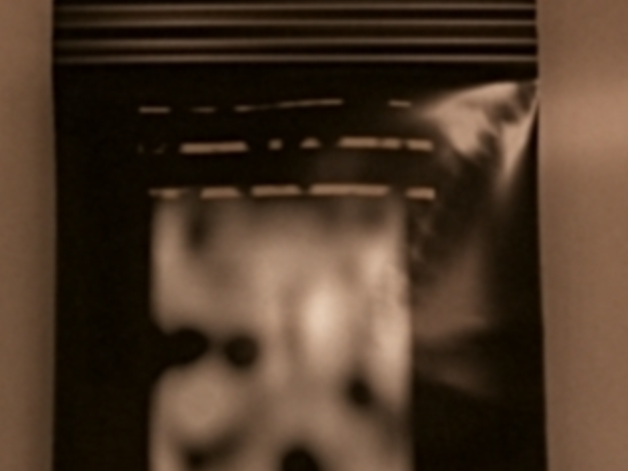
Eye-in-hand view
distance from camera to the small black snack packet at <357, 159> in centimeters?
~12.4 cm

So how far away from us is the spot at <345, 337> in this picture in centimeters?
~11.6 cm

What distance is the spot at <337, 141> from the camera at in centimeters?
~12.5 cm

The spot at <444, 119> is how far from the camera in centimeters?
~12.9 cm

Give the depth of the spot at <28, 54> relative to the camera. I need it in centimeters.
~14.0 cm

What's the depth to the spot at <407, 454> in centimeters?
~11.6 cm

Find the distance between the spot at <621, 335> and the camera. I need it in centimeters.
~13.8 cm

